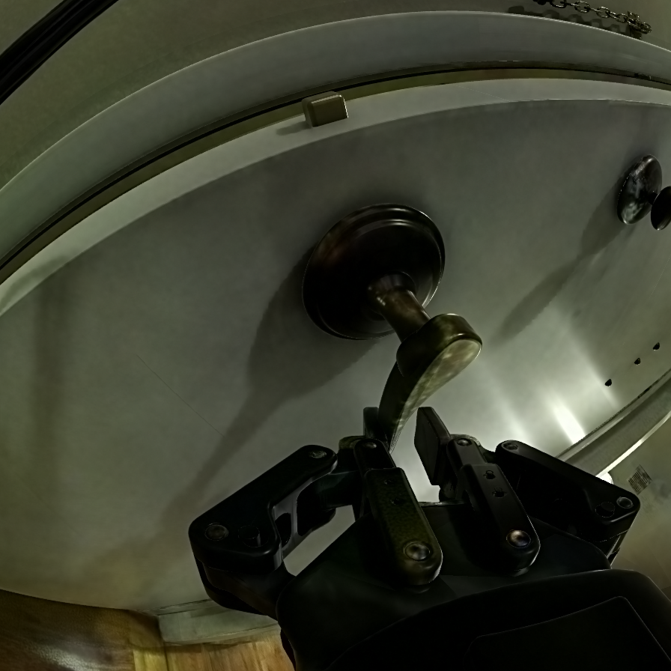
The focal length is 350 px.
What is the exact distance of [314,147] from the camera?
10.3 centimetres

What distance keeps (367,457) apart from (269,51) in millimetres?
230

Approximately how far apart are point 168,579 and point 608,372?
80.7 cm

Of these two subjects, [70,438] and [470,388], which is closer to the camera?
[70,438]

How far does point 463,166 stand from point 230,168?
0.089 m

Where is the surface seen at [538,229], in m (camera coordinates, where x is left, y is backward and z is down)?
(-0.109, -0.162, -0.059)

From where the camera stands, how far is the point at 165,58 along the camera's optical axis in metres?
0.160

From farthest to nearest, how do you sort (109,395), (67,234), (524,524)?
(109,395) → (67,234) → (524,524)

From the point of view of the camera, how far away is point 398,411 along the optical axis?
11.9cm

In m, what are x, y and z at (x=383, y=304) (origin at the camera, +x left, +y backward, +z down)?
(-0.017, -0.127, -0.011)

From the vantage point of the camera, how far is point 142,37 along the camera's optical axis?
0.475ft

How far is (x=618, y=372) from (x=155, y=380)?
650 mm

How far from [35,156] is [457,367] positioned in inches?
11.61

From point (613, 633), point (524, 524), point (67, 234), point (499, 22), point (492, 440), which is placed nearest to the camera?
point (613, 633)

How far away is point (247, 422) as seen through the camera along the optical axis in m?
0.198

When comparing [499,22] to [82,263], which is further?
[499,22]

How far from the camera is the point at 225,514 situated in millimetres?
79

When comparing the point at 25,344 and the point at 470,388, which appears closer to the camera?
the point at 25,344

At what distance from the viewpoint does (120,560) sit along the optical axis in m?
0.328

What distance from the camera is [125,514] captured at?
23.7 cm

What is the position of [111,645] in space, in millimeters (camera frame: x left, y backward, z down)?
(646, -557, 850)

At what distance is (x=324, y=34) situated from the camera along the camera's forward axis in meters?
0.165

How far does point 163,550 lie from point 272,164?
0.427 meters
